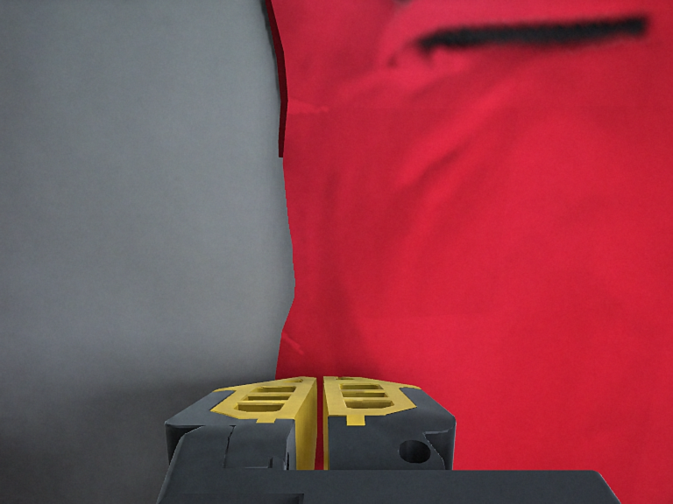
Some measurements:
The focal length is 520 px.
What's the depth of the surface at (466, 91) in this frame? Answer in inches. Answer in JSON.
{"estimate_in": 5.1}
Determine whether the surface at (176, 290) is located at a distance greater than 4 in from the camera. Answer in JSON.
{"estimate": true}
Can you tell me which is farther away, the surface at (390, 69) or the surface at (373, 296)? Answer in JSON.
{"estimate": "surface at (373, 296)"}
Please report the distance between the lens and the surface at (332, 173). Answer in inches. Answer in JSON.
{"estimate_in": 5.4}
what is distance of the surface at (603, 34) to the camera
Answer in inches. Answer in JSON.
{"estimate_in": 5.3}
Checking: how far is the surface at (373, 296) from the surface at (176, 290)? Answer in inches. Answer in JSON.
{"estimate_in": 2.3}
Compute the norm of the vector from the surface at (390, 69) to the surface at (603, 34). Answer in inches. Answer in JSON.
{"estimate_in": 2.2}
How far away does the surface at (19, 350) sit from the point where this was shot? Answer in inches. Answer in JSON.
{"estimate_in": 5.9}
